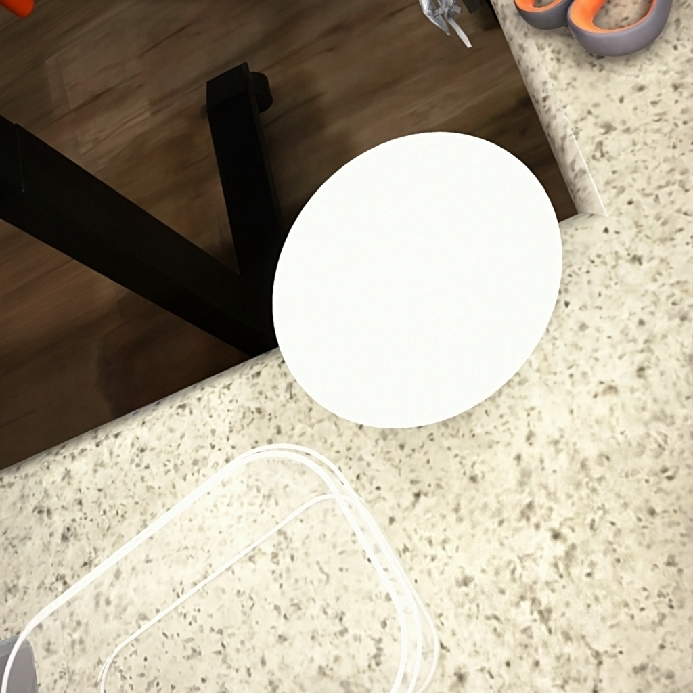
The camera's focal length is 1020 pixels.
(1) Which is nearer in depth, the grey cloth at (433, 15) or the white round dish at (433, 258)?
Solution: The white round dish
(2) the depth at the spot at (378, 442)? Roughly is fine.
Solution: 0.47 metres
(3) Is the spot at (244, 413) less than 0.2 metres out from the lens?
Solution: No
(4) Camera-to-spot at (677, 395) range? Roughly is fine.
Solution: 0.42 metres
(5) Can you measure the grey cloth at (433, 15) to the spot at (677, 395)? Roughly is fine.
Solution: 0.37 metres
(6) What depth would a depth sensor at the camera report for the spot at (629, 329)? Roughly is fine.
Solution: 0.43 metres
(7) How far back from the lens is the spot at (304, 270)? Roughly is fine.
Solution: 0.46 metres
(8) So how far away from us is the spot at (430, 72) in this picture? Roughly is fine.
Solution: 1.57 metres
